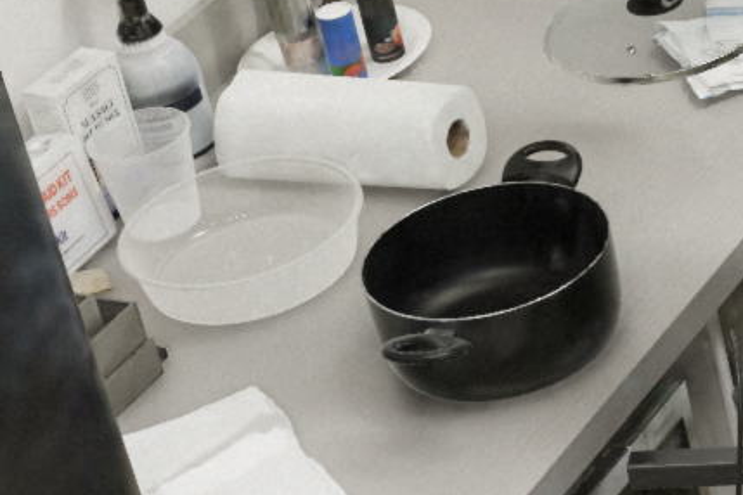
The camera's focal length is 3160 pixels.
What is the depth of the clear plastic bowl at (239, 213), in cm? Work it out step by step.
Actual size: about 24.5 cm
Opposite edges: (131, 278), (363, 201)
Size in the image = sqrt((363 - 131)^2 + (278 - 201)^2) = 244 px
Distance from the camera = focal length * actual size / size in the image = 3160 * 24.5 / 244 = 317.3 cm
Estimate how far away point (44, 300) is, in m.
2.313
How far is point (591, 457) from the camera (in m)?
2.915
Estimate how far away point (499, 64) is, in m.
3.570
